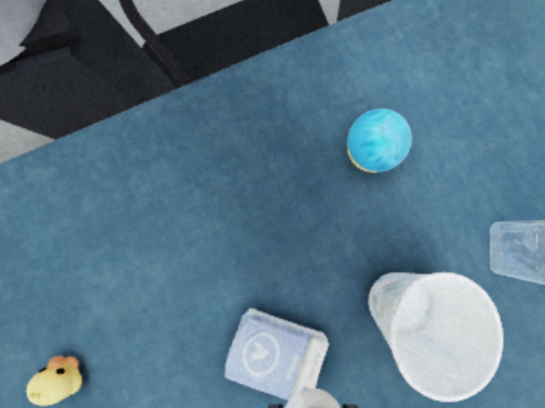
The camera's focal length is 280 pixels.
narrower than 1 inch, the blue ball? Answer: No
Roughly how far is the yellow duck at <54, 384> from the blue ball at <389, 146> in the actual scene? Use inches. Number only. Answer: 12.7
